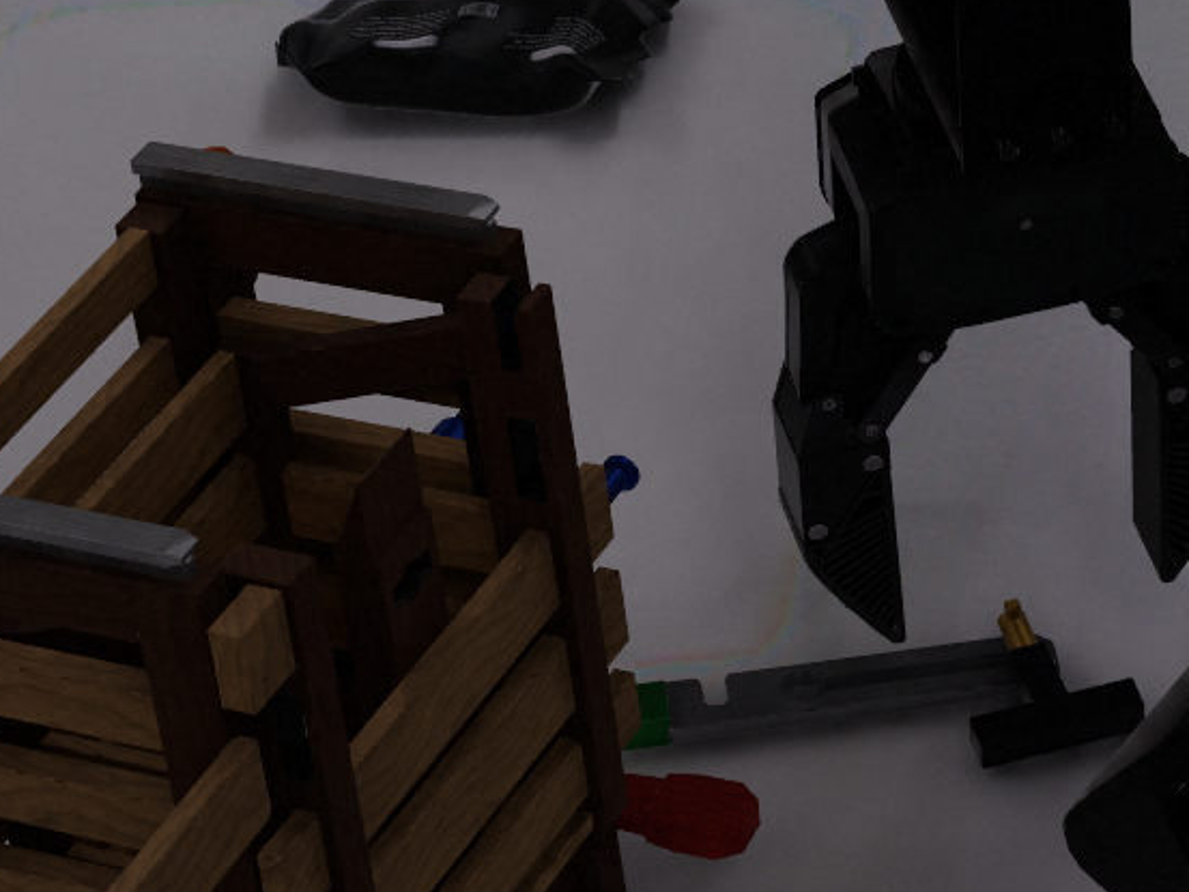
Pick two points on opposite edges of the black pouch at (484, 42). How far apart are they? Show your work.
Physical size ≈ 11.9 cm
Opposite edges: (275, 45), (642, 40)
Apparent size = sqrt((642 - 275)^2 + (45 - 40)^2) = 367 px
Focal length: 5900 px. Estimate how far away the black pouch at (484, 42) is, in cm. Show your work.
Depth = focal length * physical size / apparent size = 5900 * 11.9 / 367 = 191.3 cm
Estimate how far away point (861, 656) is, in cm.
161.4
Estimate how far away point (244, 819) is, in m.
1.336
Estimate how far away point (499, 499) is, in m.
1.445
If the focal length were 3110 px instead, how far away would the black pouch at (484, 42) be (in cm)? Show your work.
Depth = focal length * physical size / apparent size = 3110 * 11.9 / 367 = 100.8 cm
